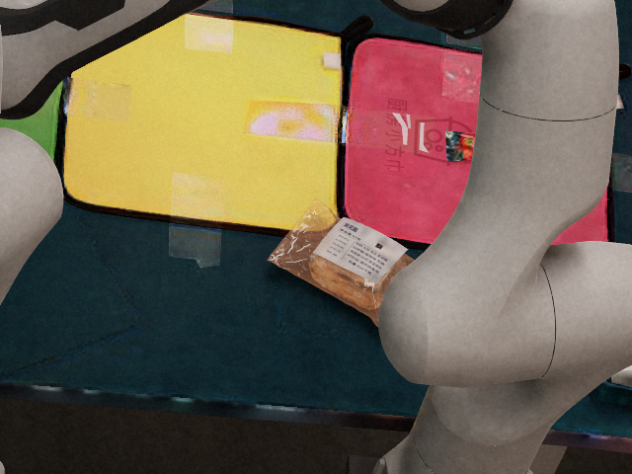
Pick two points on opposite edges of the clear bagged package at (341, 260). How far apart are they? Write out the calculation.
Physical span ≈ 7.9 cm
Edge pixels: (323, 291), (363, 225)
Apparent span = sqrt((363 - 323)^2 + (291 - 225)^2) = 77 px
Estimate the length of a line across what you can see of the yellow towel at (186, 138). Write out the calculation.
Physical span ≈ 30.2 cm
Edge pixels: (57, 135), (345, 142)
Apparent span = sqrt((345 - 57)^2 + (142 - 135)^2) = 288 px
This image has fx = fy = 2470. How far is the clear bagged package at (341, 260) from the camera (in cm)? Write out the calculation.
Distance from the camera = focal length * physical span / apparent span = 2470 * 7.9 / 77 = 253.4 cm
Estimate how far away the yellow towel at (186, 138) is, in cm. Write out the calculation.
Distance from the camera = focal length * physical span / apparent span = 2470 * 30.2 / 288 = 259.0 cm
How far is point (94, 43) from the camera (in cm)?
200.1
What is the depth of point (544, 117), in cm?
192.5
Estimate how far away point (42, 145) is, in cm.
251.0
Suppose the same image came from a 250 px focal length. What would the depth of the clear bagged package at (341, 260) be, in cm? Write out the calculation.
Distance from the camera = focal length * physical span / apparent span = 250 * 7.9 / 77 = 25.6 cm
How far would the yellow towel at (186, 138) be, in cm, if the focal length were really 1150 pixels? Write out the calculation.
Distance from the camera = focal length * physical span / apparent span = 1150 * 30.2 / 288 = 120.6 cm
